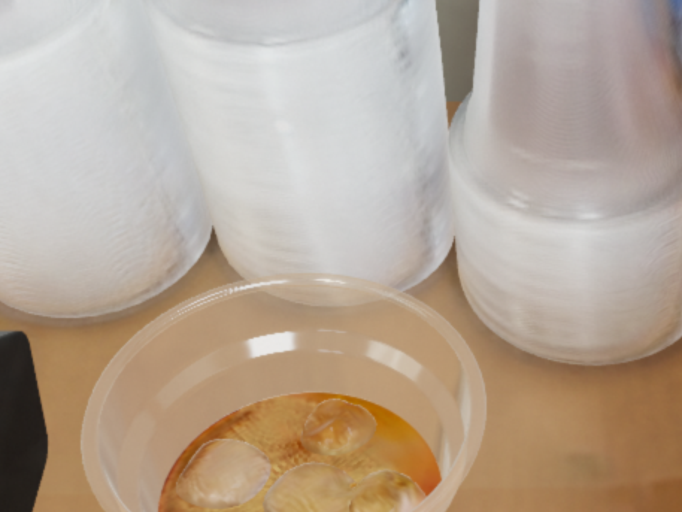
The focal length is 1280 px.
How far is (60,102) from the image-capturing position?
1.298 ft

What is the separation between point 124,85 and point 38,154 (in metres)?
0.03

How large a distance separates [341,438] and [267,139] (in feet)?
0.40

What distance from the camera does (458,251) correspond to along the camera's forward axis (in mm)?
453

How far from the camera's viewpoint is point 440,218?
459 millimetres

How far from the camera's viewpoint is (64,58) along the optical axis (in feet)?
1.27

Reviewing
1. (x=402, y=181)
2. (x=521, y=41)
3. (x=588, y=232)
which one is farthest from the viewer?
(x=402, y=181)

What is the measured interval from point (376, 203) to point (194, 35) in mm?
85

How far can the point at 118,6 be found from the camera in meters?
0.40

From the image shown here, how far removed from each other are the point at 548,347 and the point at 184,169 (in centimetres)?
14.2

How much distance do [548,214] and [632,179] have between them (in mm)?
28

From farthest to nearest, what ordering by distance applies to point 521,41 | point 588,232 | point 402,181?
point 402,181 → point 588,232 → point 521,41

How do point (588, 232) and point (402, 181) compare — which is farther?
point (402, 181)

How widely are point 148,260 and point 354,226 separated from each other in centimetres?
7.9

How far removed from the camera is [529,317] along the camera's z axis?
429 mm

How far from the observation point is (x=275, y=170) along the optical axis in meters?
0.41

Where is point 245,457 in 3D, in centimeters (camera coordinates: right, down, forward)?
(-2.3, 4.9, 31.2)

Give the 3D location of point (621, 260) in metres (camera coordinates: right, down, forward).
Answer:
(0.089, 0.001, 0.400)

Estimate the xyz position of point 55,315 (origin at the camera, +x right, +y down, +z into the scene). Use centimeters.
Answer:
(-10.1, 2.2, 47.2)

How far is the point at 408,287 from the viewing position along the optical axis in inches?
18.38

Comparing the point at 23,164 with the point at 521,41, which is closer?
the point at 521,41

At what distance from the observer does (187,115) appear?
42.0cm
